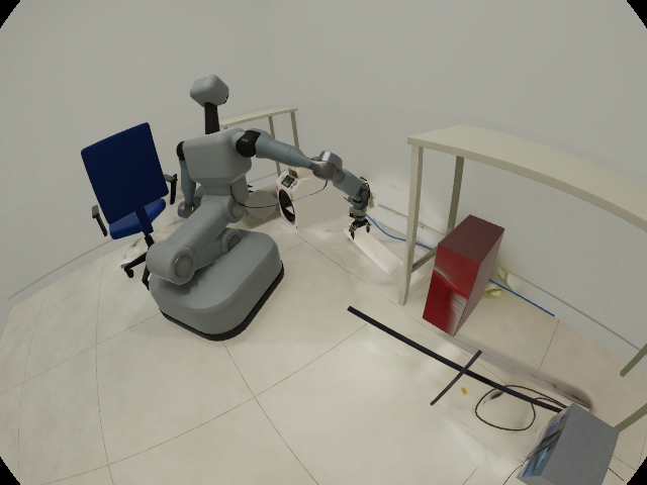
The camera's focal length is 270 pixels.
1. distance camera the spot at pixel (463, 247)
856 millimeters
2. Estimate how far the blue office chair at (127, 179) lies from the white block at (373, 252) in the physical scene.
1356 millimeters
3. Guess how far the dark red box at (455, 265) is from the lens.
861 millimeters
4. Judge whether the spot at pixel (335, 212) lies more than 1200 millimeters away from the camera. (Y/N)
Y
